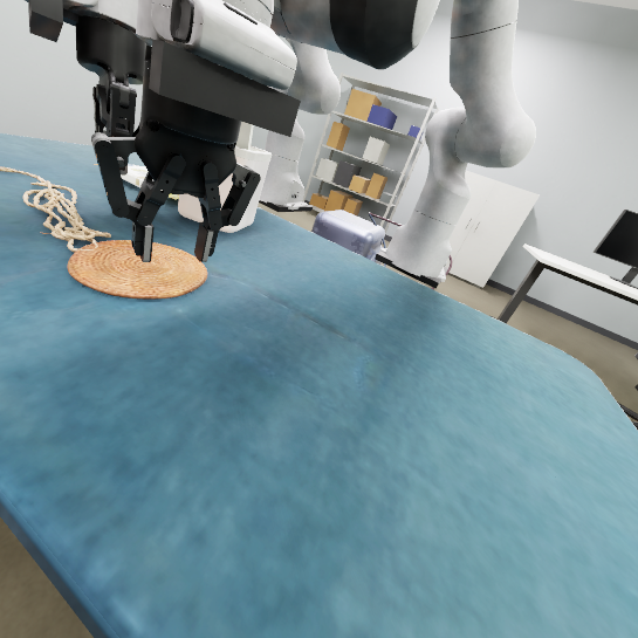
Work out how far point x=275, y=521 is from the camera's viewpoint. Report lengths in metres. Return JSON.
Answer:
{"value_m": 0.215}
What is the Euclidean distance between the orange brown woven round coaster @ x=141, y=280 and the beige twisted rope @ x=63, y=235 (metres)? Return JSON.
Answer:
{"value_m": 0.134}
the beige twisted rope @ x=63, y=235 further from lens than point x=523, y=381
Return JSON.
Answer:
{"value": false}
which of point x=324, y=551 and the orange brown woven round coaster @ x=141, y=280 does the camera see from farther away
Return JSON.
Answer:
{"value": "orange brown woven round coaster @ x=141, y=280"}
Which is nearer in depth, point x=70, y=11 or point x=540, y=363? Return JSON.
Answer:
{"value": "point x=70, y=11"}
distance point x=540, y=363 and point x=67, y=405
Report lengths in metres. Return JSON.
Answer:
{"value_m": 0.666}
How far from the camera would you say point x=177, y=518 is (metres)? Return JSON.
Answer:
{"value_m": 0.198}
